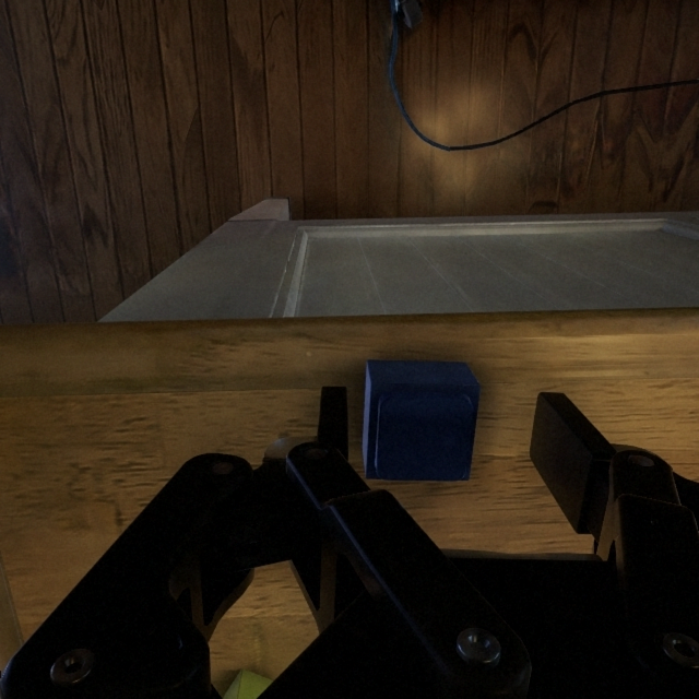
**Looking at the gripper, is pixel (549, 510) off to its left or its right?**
Should be right.

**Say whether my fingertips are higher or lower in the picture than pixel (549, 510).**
In the picture, the fingertips appear higher than pixel (549, 510).

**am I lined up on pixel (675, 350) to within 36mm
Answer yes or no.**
no

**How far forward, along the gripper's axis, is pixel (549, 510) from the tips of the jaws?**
About 19mm.

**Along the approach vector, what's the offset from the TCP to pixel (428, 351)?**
About 21mm along the axis.

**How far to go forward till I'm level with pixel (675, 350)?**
That'd be 22mm.

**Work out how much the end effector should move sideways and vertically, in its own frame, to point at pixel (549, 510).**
The gripper should go 45mm to the right and 47mm down.

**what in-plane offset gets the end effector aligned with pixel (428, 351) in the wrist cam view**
That's 0mm to the left and 12mm up.

